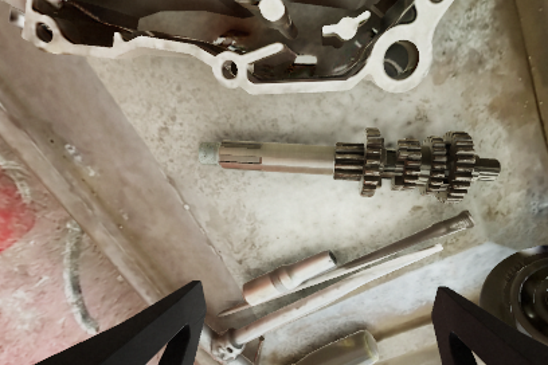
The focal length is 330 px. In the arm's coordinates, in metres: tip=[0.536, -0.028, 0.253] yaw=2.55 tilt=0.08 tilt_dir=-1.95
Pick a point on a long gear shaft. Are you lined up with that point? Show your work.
Long gear shaft: pixel (423, 169)
Where the gripper would land: (321, 169)
Offset right in the image ≈ 0.068 m
Offset up in the image ≈ 0.012 m
Image right, in the arm's axes = (cos(yaw), sin(yaw)) = (cos(2.55), sin(2.55)) = (-0.830, 0.558)
Image up, in the arm's axes = (-sin(yaw), cos(yaw)) = (-0.558, -0.830)
Move = offset right * image right + offset up * image up = 0.068 * (-0.830, 0.558) + 0.012 * (-0.558, -0.830) = (-0.063, 0.028) m
Goal = tip + move = (0.536, -0.028) + (-0.063, 0.028) = (0.473, 0.000) m
Length of the move = sqrt((-0.063)^2 + 0.028^2) = 0.069 m
Lined up (within 0.02 m)? 0.069 >= 0.02, so no
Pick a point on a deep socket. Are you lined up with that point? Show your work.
Deep socket: pixel (271, 281)
Where the gripper would land: (321, 169)
Offset right in the image ≈ -0.040 m
Offset up in the image ≈ -0.094 m
Image right, in the arm's axes = (cos(yaw), sin(yaw)) = (cos(2.55), sin(2.55)) = (-0.830, 0.558)
Image up, in the arm's axes = (-sin(yaw), cos(yaw)) = (-0.558, -0.830)
Move = offset right * image right + offset up * image up = -0.040 * (-0.830, 0.558) + (-0.094) * (-0.558, -0.830) = (0.086, 0.056) m
Goal = tip + move = (0.536, -0.028) + (0.086, 0.056) = (0.622, 0.028) m
Length of the move = sqrt(0.086^2 + 0.056^2) = 0.103 m
Lined up (within 0.02 m)? 0.103 >= 0.02, so no
